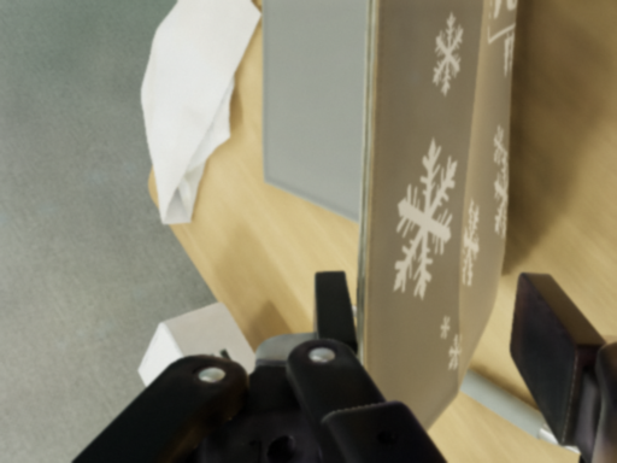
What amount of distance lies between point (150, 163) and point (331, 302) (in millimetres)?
614

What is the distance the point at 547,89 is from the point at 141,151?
0.523m

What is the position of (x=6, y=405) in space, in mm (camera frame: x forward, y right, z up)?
(541, -224, -129)

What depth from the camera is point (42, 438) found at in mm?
535

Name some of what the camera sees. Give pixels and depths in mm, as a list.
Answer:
- white napkin [195, 117]: 477 mm

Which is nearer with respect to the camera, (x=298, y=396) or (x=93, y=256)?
(x=298, y=396)

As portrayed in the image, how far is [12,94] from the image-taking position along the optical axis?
73.7 cm

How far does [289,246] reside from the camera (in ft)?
1.496

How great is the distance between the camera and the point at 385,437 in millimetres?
96

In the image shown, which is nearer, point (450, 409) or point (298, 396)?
point (298, 396)

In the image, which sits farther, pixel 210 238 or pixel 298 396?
pixel 210 238

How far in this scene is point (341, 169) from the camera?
0.393 m

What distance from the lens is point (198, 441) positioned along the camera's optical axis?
0.351 ft

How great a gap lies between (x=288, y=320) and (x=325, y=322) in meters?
0.339

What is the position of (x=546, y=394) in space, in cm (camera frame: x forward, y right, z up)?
(14.7, 4.8, -3.3)

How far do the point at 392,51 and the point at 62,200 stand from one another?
570 mm

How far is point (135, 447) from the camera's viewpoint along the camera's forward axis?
0.322 feet

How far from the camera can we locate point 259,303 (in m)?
0.500
